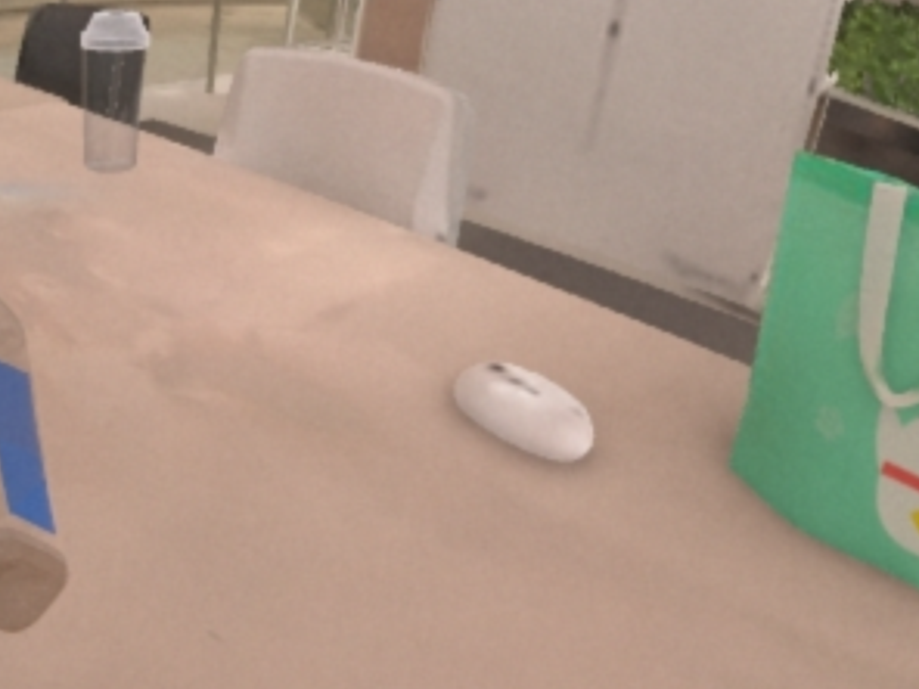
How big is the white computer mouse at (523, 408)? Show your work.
Real span ≈ 11.4 cm
Edge pixels: (459, 376), (592, 442)
Span in the image = sqrt((592 - 459)^2 + (442 - 376)^2) = 148 px
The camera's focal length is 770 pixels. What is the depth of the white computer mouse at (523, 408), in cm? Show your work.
Depth = focal length * real span / span in the image = 770 * 11.4 / 148 = 59.3 cm
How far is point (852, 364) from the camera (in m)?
0.48
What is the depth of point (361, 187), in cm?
112.7
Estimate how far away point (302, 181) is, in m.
1.17
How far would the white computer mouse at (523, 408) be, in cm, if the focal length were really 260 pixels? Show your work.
Depth = focal length * real span / span in the image = 260 * 11.4 / 148 = 20.0 cm
